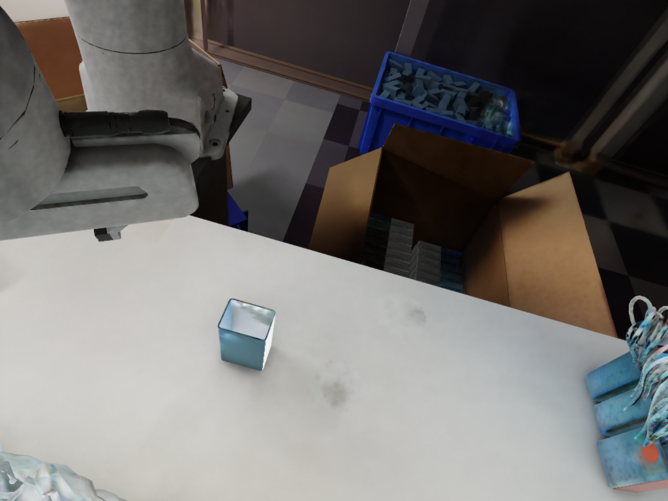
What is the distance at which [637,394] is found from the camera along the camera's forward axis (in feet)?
1.184

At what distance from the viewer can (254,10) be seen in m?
1.883

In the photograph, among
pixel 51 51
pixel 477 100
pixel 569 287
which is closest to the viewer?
pixel 569 287

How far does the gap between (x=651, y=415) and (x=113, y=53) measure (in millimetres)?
593

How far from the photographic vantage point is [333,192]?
3.302 ft

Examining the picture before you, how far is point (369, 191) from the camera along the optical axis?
942mm

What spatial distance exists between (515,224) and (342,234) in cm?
43.3

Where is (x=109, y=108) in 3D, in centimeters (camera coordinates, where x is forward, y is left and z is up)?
(42.8, 25.0, 15.8)

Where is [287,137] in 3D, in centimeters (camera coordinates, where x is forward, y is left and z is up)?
(165.8, 20.1, 48.5)

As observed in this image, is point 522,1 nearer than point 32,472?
No

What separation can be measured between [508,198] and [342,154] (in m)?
0.818

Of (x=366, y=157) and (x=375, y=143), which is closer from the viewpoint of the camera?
(x=366, y=157)

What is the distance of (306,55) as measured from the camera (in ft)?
6.547

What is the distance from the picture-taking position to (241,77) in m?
1.882

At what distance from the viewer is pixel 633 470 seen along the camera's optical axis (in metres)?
0.340

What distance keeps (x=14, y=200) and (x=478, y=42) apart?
80.54 inches

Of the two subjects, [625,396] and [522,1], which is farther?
[522,1]

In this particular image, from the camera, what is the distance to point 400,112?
147.5cm

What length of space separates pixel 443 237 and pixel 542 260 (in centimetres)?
38.2

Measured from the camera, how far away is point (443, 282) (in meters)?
1.124

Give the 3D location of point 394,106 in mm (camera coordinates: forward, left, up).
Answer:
(1463, -230, 547)

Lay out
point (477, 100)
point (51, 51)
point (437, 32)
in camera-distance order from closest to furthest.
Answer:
1. point (51, 51)
2. point (477, 100)
3. point (437, 32)

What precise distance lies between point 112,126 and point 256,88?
1.836m
